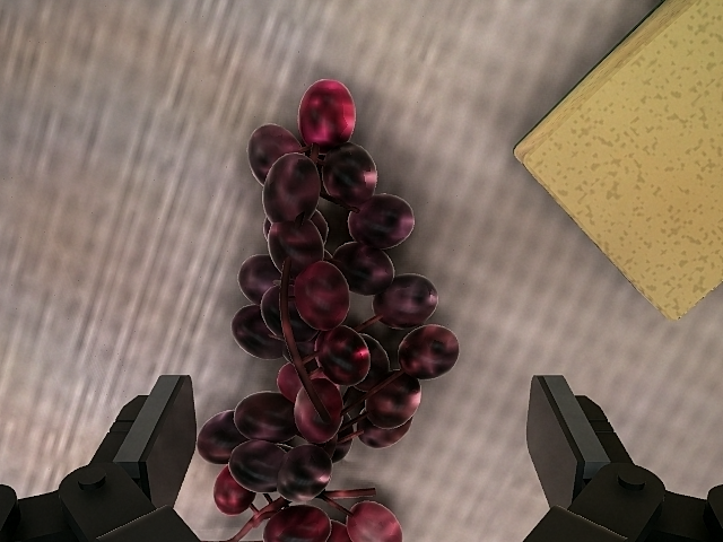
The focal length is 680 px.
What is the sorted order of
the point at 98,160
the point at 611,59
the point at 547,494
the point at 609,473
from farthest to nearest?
the point at 98,160 > the point at 611,59 > the point at 547,494 > the point at 609,473

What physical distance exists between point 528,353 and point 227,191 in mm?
114

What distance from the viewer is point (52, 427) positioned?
0.239 meters

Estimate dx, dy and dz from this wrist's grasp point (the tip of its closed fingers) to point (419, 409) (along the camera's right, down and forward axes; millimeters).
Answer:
(20, 16, 59)

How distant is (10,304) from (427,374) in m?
0.141

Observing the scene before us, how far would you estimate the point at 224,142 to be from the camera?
21.2cm

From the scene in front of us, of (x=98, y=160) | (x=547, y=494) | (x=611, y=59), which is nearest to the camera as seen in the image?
(x=547, y=494)

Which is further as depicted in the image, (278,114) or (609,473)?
(278,114)

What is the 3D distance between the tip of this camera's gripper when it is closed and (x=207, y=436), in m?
0.071

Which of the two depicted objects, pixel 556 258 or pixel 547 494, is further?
pixel 556 258

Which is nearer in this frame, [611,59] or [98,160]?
[611,59]

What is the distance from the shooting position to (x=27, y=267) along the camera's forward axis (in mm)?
223

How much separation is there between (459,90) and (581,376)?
4.16 inches

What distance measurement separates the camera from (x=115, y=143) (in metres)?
0.212

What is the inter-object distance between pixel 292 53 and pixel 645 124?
103mm

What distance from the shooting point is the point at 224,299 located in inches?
8.89

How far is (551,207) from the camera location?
0.713ft

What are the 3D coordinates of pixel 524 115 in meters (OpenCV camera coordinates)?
(0.051, -0.048, 0.210)

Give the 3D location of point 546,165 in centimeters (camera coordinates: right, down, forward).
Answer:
(5.0, -2.8, 18.2)

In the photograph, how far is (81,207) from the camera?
21.8 centimetres

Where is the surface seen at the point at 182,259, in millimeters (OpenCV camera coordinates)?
(-59, -4, 222)

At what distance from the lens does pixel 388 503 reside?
0.246m

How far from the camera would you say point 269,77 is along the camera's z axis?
0.207 m

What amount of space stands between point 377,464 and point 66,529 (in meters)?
0.136

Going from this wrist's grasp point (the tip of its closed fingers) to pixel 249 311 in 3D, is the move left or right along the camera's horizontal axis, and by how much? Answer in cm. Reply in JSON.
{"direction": "left", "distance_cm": 3.5}

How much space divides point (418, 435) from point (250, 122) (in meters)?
0.121

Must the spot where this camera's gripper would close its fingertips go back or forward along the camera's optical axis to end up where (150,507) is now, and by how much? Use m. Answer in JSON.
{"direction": "back", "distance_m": 0.058}
